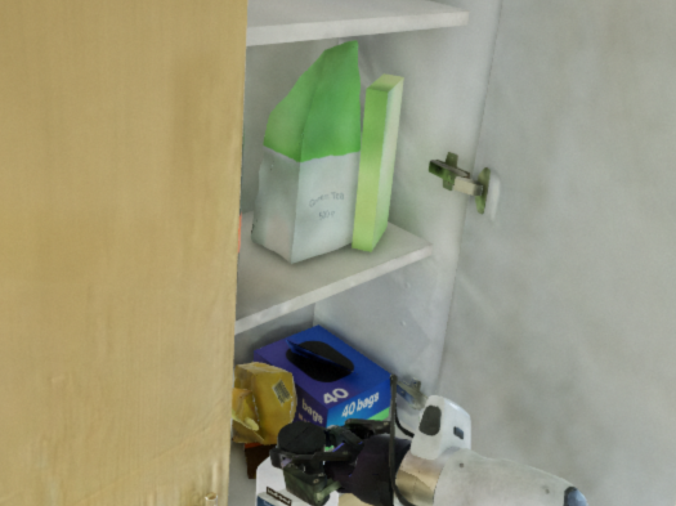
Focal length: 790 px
Camera distance of the spot at (607, 341)?
818 millimetres.

How far is the spot at (465, 314) from where the picture was taken?
1055 millimetres.

I'd like to know which is nearer the camera: the spot at (53, 473) or the spot at (577, 67).
The spot at (53, 473).

